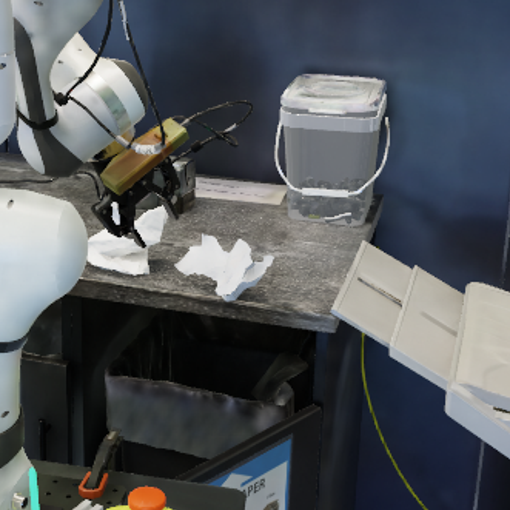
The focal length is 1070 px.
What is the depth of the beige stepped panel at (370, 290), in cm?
174.3
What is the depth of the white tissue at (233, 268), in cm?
181.4
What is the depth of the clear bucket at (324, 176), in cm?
216.9
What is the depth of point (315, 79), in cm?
219.4
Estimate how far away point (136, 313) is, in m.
2.188
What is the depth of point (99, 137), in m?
1.378
